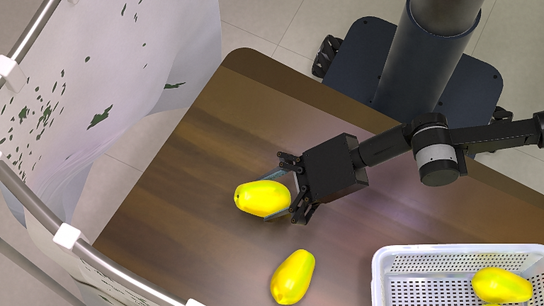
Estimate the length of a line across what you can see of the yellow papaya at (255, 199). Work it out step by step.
True size: about 10.5 cm
Endpoints: (235, 203), (290, 194)
Size in the image = sqrt((290 - 235)^2 + (203 - 194)^2) = 56 px
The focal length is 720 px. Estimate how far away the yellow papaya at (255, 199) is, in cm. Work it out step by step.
Depth = focal length * true size / size in the image = 720 * 10.5 / 56 = 135.0 cm
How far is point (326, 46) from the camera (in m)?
2.252
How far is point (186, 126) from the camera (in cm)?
150.7
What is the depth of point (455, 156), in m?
1.100
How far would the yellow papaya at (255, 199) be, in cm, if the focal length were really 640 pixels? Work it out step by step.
Depth = focal length * true size / size in the image = 640 * 10.5 / 56 = 120.0 cm
